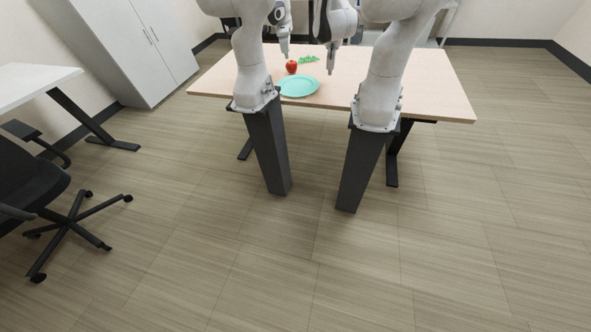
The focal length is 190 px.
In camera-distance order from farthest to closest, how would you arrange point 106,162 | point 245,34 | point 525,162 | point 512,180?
point 106,162, point 525,162, point 512,180, point 245,34

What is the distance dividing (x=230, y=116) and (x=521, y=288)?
2474 millimetres

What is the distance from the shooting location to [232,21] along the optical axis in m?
2.19

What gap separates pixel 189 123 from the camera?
205.2 cm

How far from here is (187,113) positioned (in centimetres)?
217.9

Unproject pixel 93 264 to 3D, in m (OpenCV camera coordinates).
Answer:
(-1.275, 0.621, 1.203)

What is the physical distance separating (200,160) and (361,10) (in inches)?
63.84

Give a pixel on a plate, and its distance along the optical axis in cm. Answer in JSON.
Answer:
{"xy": [299, 85], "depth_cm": 107.8}

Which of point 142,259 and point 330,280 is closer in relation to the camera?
point 330,280

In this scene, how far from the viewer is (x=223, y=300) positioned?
1.04 m

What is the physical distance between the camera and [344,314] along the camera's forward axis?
0.97 metres

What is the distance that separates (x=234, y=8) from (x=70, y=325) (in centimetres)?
172.6

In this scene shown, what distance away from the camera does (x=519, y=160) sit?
148.3cm

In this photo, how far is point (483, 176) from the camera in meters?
1.42

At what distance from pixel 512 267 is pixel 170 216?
212.6 cm

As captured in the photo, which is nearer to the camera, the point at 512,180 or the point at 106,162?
the point at 512,180

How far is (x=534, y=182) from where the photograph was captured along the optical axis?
1358 mm

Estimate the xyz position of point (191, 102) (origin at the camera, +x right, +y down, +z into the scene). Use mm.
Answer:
(-1265, -777, 2321)
